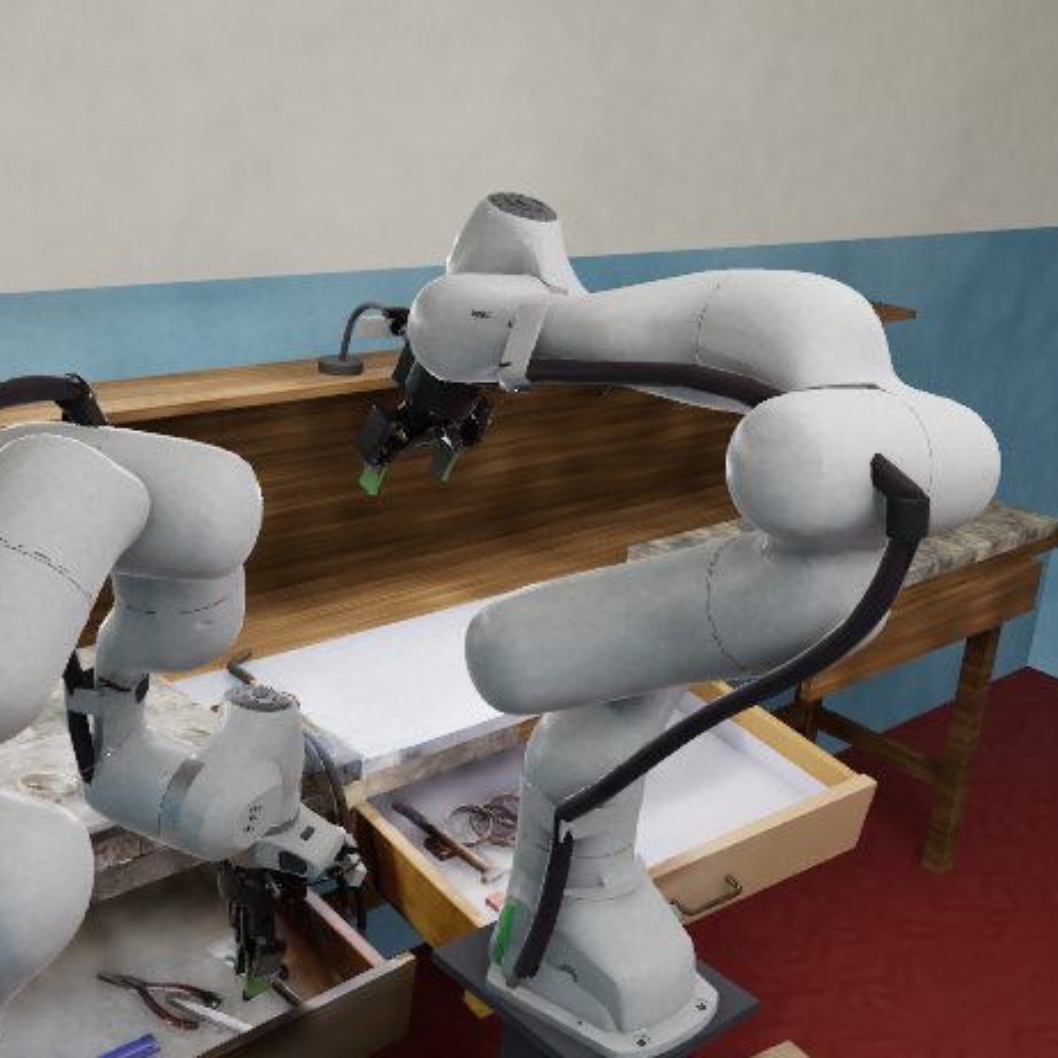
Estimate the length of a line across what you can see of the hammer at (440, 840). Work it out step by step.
True span: about 16.1 cm
Edges: (394, 810), (500, 879)
Span in pixels = sqrt((500 - 394)^2 + (879 - 810)^2) = 126 px
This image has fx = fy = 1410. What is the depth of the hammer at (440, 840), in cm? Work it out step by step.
Depth = focal length * true span / span in pixels = 1410 * 16.1 / 126 = 180.2 cm
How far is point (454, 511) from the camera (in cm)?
247.4
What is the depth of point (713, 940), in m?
2.936
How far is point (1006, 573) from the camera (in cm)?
271.0
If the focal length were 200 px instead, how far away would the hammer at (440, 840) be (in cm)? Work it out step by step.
Depth = focal length * true span / span in pixels = 200 * 16.1 / 126 = 25.6 cm
